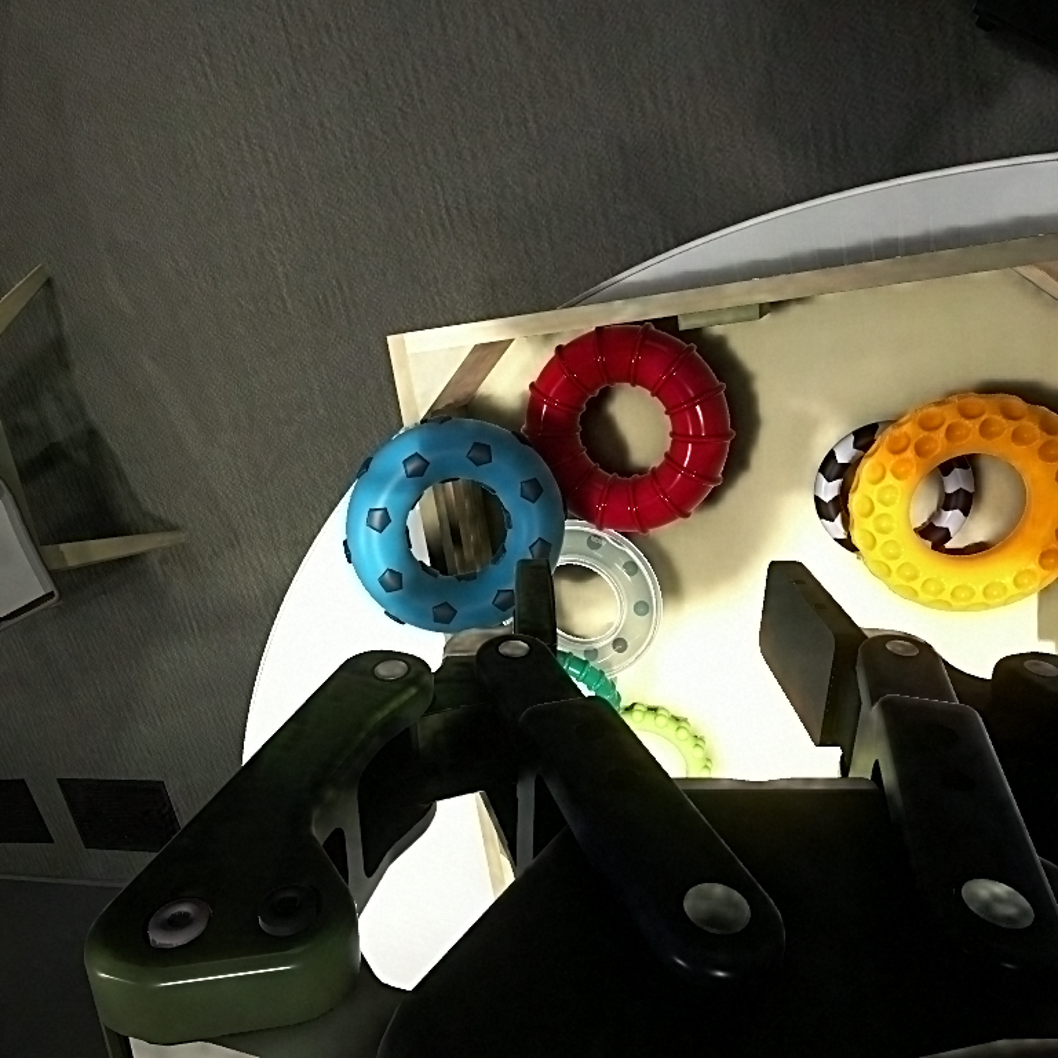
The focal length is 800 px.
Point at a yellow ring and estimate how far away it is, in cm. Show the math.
Position in the image: (1003, 579)
Edges: (952, 395), (952, 611)
Apparent size = 611 - 395 = 216 px
Physical size ≈ 8.6 cm
Distance from the camera = focal length · physical size / apparent size = 800 · 8.6 / 216 = 31.9 cm
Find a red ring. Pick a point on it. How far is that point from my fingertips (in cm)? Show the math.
Where the fingertips would meet: at (653, 596), depth ≈ 17.2 cm
Red ring: at (559, 411), depth ≈ 35.5 cm
Ahead = object depth - fingertip depth = 35.5 - 17.2 = 18.3 cm
Right of the fingertips ≈ -1.3 cm
Down from the fingertips ≈ -6.7 cm
Straight-line distance = √(ahead² + right² + down²) = √(18.3² + (-1.3)² + (-6.7)²) = 19.5 cm
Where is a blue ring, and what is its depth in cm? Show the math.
Position in the image: (391, 499)
Edges: (365, 589), (544, 462)
Apparent size = √((544 - 365)² + (589 - 462)²) = 219 px
Physical size ≈ 9.4 cm
Distance from the camera = focal length · physical size / apparent size = 800 · 9.4 / 219 = 34.3 cm
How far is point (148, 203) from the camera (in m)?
1.666
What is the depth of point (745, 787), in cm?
9.8
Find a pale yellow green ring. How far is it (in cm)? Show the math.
Position in the image: (681, 732)
Edges: (636, 705), (711, 770)
Apparent size = √((711 - 636)² + (770 - 705)²) = 99 px
Physical size ≈ 4.8 cm
Distance from the camera = focal length · physical size / apparent size = 800 · 4.8 / 99 = 38.8 cm
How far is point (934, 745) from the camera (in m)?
0.094
